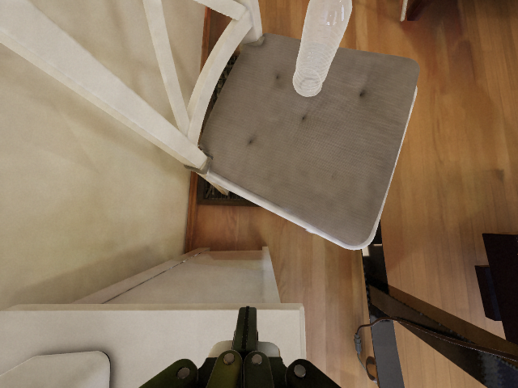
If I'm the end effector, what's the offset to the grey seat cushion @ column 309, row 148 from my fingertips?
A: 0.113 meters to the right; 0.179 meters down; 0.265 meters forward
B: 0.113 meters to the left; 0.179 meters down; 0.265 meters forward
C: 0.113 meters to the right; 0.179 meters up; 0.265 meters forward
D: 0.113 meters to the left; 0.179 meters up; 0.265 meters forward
C
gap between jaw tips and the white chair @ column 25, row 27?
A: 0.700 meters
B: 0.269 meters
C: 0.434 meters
B
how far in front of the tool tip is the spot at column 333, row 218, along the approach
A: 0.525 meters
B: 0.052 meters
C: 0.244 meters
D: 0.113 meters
C
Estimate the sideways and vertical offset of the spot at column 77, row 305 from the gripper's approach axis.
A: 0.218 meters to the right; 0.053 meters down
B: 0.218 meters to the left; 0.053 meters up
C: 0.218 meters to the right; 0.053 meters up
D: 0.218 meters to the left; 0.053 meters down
D
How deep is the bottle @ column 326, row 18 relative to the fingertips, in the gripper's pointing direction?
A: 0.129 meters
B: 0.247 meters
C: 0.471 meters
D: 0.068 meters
A
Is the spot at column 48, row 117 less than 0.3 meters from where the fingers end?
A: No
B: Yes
A
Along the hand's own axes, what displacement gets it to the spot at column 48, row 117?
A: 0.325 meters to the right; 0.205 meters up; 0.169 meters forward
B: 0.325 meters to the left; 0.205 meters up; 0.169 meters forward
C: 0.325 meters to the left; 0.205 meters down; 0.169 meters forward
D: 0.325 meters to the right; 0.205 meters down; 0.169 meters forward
B
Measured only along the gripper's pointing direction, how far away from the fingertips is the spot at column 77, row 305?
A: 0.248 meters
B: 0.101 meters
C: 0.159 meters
B
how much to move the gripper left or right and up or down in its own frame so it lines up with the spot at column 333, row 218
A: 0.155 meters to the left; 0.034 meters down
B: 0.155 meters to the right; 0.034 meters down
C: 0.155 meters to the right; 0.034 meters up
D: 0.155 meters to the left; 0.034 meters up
C
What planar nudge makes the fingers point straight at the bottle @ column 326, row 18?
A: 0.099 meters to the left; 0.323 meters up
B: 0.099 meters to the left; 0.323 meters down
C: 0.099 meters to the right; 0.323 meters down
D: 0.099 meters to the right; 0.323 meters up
D
